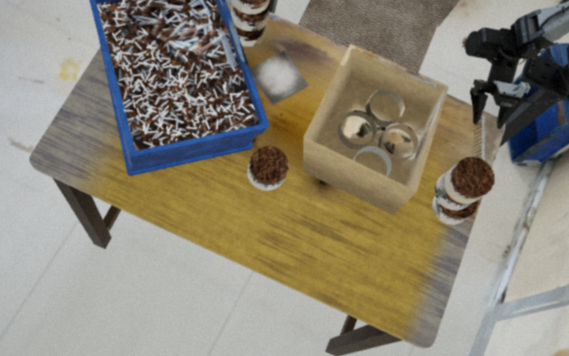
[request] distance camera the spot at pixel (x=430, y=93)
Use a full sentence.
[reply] The depth of the spot at pixel (x=430, y=93) is 1.46 m.
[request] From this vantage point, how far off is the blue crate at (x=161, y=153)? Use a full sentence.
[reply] In camera coordinates, the blue crate at (x=161, y=153) has a depth of 1.32 m.
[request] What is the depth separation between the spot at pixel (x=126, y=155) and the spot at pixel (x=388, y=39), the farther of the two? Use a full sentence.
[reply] Measured from the camera, the spot at pixel (x=388, y=39) sits behind the spot at pixel (x=126, y=155) by 0.63 m.
